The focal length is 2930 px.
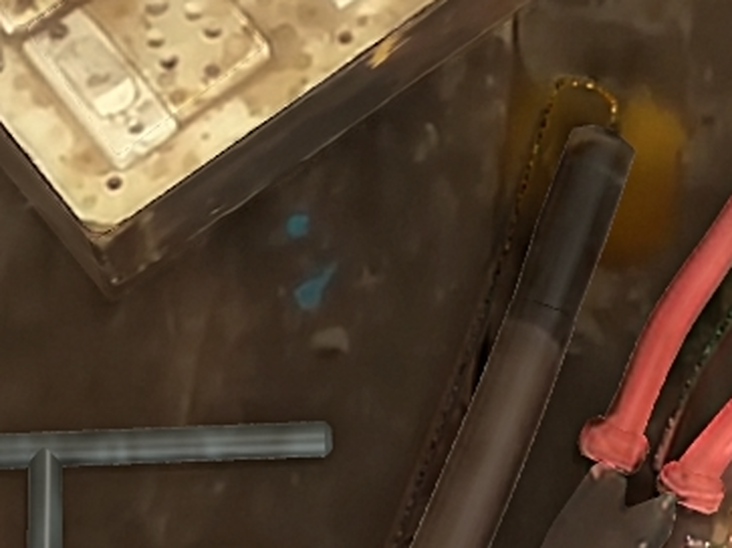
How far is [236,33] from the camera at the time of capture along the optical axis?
2.943ft

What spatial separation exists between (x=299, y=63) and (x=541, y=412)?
13.0cm

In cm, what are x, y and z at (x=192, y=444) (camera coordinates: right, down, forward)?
(-5.3, 5.2, 89.6)

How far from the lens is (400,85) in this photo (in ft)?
3.075

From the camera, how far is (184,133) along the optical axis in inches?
34.92

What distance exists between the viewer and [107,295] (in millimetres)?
922

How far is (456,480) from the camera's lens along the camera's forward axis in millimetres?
882

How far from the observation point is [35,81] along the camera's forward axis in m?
0.894

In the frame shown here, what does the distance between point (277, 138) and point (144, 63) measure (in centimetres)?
4.8

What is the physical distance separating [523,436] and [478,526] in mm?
32

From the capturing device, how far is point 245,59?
89.4 centimetres

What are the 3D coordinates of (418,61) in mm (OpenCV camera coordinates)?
(17, -68, 931)

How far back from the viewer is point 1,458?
897 mm
